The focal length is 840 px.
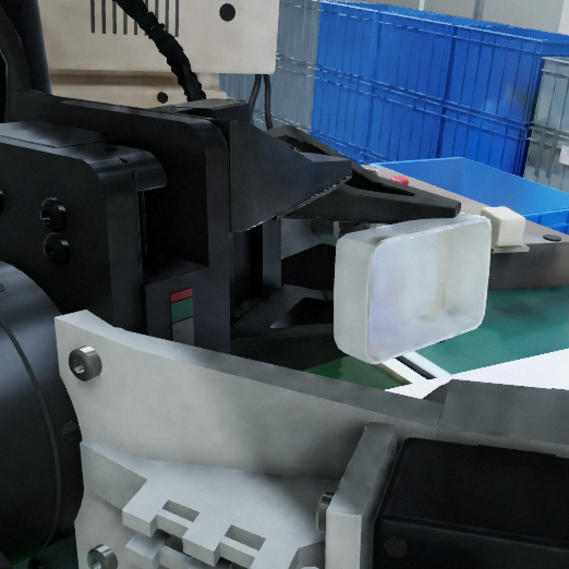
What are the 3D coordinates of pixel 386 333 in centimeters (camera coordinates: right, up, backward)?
(3.3, -1.6, -27.1)

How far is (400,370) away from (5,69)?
45.1 centimetres

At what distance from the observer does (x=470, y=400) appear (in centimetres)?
13.5

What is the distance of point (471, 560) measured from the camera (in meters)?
0.10

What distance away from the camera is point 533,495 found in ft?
0.36

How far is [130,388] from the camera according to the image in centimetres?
13.7

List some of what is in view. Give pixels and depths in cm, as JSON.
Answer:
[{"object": "rectangular container", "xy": [414, 262], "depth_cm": 27.8}]

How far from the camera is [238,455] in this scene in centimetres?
13.6

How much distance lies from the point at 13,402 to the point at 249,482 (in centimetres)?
4.0

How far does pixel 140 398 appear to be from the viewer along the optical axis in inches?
5.38

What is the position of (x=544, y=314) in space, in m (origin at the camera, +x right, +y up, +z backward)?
(0.257, -0.030, -0.816)

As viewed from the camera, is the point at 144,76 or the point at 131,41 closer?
the point at 131,41

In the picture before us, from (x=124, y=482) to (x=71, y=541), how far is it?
1.55 inches

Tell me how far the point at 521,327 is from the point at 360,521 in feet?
2.33

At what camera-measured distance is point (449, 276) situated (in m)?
0.29

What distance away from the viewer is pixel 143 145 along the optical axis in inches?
6.20

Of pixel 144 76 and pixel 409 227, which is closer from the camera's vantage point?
pixel 409 227

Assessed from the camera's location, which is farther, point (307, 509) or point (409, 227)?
point (409, 227)
